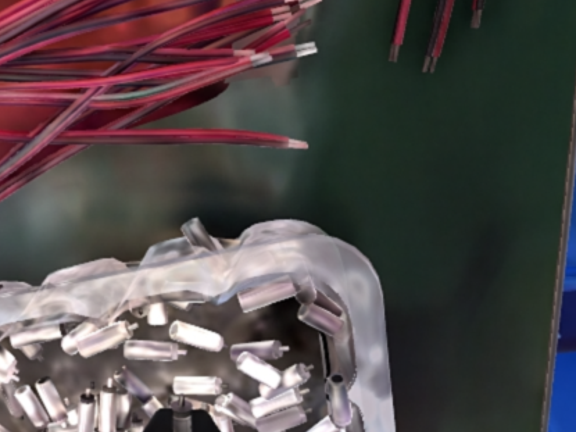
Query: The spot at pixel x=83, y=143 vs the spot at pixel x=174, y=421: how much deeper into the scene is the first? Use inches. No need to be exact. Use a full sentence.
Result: The depth offset of the spot at pixel x=83, y=143 relative to the spot at pixel x=174, y=421 is 1 inch.
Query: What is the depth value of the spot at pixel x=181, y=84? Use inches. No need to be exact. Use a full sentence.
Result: The camera's distance to the spot at pixel x=181, y=84 comes out to 5 inches.
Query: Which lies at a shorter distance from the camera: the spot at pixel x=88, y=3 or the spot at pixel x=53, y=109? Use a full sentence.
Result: Between the spot at pixel x=88, y=3 and the spot at pixel x=53, y=109, the lens is nearest to the spot at pixel x=88, y=3.
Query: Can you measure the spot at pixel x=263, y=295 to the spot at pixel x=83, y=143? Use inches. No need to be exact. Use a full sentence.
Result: The spot at pixel x=83, y=143 lies at a distance from the spot at pixel x=263, y=295 of about 2 inches.
